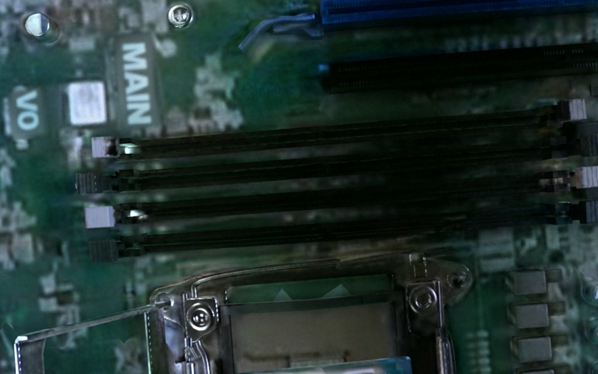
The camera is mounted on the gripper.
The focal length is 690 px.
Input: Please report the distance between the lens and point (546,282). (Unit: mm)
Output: 224
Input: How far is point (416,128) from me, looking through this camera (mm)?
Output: 223
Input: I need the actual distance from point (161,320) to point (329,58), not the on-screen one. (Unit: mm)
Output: 99
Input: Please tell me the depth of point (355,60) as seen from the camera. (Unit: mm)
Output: 227
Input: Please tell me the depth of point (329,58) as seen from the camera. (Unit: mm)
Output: 227
